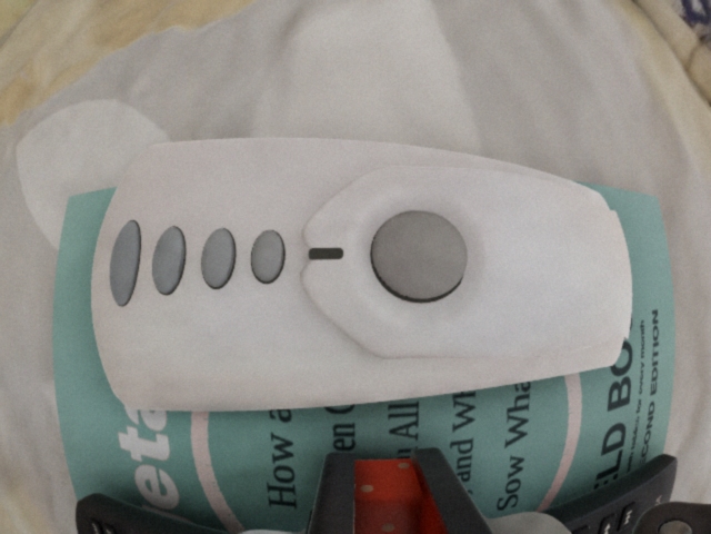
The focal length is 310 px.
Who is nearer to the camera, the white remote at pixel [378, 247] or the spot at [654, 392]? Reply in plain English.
That's the white remote at pixel [378, 247].

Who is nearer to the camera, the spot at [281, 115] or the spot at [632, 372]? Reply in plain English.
That's the spot at [632, 372].

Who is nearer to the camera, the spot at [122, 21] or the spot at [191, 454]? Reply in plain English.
That's the spot at [191, 454].

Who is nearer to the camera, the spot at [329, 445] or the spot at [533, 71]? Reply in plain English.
That's the spot at [329, 445].

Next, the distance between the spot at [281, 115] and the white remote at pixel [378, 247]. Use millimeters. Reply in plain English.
Just about 96 millimetres.

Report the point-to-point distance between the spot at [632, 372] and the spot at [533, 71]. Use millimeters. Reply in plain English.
It comes to 141 millimetres.

